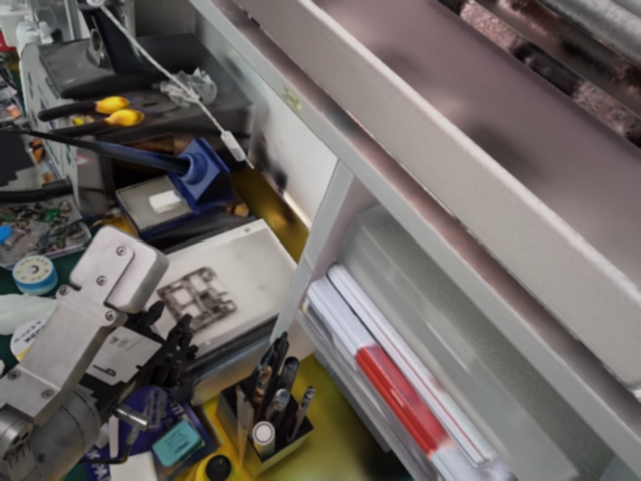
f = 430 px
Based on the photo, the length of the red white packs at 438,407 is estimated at 16 centimeters.
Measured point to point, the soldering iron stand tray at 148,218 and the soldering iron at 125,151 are 9 centimeters apart.
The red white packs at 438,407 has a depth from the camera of 28 centimeters.
